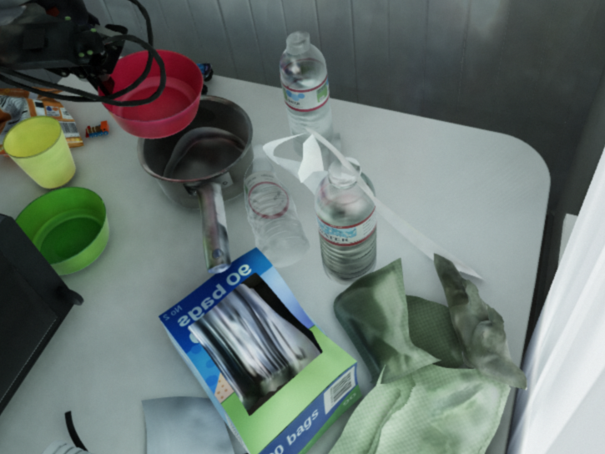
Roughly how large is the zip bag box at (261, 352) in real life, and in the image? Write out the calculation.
True size: about 20.2 cm
Edges: (207, 280), (322, 434)
Size in the image = sqrt((322 - 207)^2 + (434 - 280)^2) = 192 px
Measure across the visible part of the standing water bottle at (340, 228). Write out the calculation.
True size: about 6.4 cm
Edges: (318, 232), (376, 224)
Size in the image = sqrt((376 - 318)^2 + (232 - 224)^2) = 59 px
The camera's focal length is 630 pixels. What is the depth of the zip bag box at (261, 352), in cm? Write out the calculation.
Distance = focal length * true size / size in the image = 630 * 20.2 / 192 = 66.3 cm
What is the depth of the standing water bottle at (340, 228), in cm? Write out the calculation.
Distance = focal length * true size / size in the image = 630 * 6.4 / 59 = 68.3 cm
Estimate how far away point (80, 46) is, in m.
0.552
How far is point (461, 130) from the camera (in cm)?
92.2
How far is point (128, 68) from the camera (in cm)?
77.6
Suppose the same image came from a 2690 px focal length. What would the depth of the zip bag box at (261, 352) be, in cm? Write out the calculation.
Distance = focal length * true size / size in the image = 2690 * 20.2 / 192 = 283.0 cm
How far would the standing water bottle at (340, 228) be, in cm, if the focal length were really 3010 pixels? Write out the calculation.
Distance = focal length * true size / size in the image = 3010 * 6.4 / 59 = 326.5 cm
